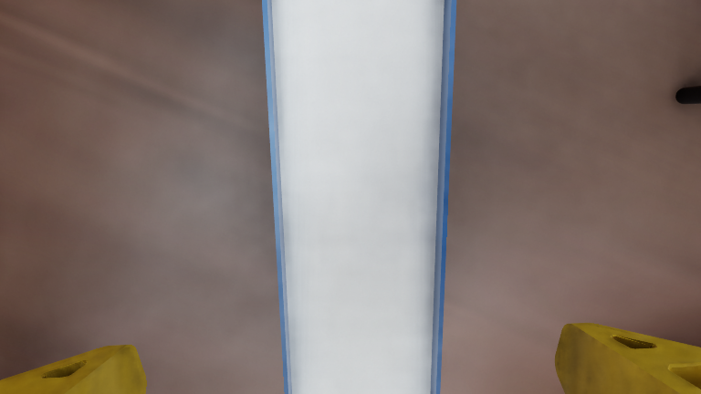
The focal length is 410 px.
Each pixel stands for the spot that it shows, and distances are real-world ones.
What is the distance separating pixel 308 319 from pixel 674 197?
277 mm

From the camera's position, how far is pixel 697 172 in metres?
0.27

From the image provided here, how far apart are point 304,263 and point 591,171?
0.23m

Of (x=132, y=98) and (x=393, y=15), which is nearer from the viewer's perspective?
(x=393, y=15)

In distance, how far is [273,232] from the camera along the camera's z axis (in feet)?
0.87

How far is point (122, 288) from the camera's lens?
0.891 feet

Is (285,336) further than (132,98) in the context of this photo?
No

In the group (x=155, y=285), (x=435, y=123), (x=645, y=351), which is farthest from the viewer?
(x=155, y=285)

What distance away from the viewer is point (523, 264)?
0.905ft

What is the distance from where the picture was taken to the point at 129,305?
0.900 ft

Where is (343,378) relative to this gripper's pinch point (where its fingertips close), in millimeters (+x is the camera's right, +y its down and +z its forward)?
(-2, 13, 17)

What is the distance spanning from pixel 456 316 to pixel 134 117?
24.4 cm

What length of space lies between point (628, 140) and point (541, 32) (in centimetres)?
8.9

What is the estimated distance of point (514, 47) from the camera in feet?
0.80

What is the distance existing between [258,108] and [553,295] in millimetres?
231

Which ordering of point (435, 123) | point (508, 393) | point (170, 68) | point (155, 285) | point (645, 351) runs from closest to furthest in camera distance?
1. point (645, 351)
2. point (435, 123)
3. point (170, 68)
4. point (155, 285)
5. point (508, 393)

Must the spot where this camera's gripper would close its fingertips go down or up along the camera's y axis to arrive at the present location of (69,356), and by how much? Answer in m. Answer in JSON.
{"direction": "down", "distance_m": 0.074}

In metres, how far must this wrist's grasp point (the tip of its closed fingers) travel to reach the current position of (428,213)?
0.04

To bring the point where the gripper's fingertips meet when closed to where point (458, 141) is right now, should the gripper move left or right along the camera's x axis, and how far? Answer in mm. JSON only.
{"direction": "right", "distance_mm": 67}

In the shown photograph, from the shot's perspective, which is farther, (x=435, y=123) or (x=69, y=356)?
(x=69, y=356)

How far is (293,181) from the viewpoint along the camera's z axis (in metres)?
0.10

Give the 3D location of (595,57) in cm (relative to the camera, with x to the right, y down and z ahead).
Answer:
(14.7, -8.4, 24.7)

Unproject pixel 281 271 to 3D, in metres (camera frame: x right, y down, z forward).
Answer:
(-0.016, 0.017, 0.096)

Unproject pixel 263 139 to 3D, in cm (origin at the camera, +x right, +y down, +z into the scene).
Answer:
(-5.4, -3.6, 25.2)

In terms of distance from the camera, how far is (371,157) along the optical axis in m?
0.10

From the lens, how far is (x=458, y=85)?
0.815 feet

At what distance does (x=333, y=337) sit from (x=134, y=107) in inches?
8.17
